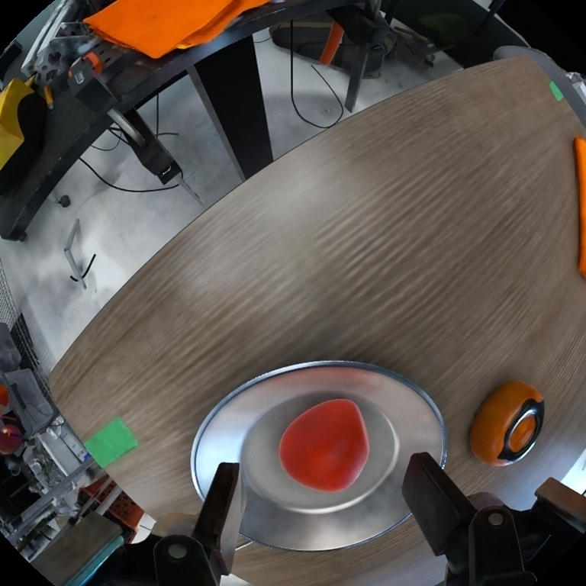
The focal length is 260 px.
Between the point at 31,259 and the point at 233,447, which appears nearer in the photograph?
the point at 233,447

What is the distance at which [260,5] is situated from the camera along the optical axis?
0.121 meters

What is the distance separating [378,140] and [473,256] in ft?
0.291

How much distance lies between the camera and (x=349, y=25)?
0.173 meters

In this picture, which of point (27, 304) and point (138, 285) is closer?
point (138, 285)

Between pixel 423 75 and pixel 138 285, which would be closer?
pixel 138 285

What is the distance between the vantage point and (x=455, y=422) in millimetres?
129

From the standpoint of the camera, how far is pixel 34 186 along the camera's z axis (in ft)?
0.406

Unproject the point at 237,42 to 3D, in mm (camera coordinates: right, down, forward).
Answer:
(-63, -287, 194)

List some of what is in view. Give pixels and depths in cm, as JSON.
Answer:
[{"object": "orange black toy", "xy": [504, 409], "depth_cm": 10.8}, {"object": "red toy", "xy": [342, 445], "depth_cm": 9.1}]

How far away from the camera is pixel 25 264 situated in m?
0.833

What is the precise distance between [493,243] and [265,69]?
1155 mm

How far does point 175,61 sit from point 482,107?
23.7cm

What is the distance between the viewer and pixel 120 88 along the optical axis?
0.123 meters

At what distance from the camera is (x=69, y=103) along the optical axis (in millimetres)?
123

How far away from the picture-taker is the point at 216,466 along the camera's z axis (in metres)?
0.114

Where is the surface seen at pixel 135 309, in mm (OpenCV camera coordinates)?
(-89, 9, 128)

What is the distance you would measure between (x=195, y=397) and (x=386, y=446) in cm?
11.4
